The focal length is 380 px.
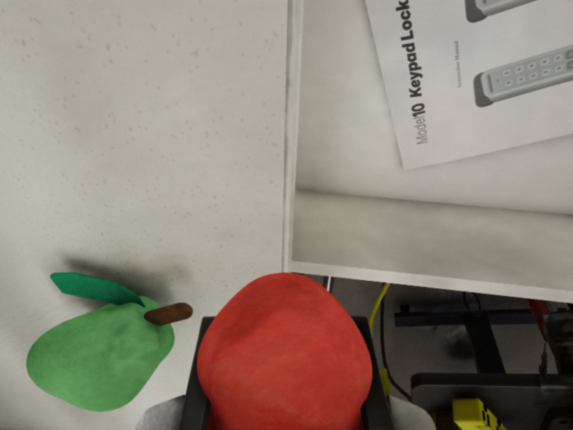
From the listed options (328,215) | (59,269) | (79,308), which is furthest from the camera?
(328,215)

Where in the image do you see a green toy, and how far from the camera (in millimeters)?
[104,363], 194 millimeters

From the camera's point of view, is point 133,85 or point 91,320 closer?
point 133,85

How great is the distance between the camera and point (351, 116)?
1.026ft

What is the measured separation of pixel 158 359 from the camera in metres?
0.210

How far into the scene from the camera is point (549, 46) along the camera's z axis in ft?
0.853

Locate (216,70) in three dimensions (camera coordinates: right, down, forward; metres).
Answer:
(-0.025, -0.051, 0.136)

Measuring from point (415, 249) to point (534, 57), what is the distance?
159 mm

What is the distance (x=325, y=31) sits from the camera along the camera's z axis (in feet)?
0.894

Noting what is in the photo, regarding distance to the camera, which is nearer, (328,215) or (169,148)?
(169,148)

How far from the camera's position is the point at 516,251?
312 millimetres

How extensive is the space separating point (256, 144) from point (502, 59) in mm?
215

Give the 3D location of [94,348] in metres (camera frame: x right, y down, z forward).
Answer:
(-0.097, 0.067, 0.192)

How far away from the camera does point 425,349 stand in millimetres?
1799

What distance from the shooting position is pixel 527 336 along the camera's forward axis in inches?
64.63

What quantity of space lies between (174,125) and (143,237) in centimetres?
7.3

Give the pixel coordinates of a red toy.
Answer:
[252,363]

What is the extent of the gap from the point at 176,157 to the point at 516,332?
1869mm

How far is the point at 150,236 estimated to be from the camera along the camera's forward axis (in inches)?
7.79
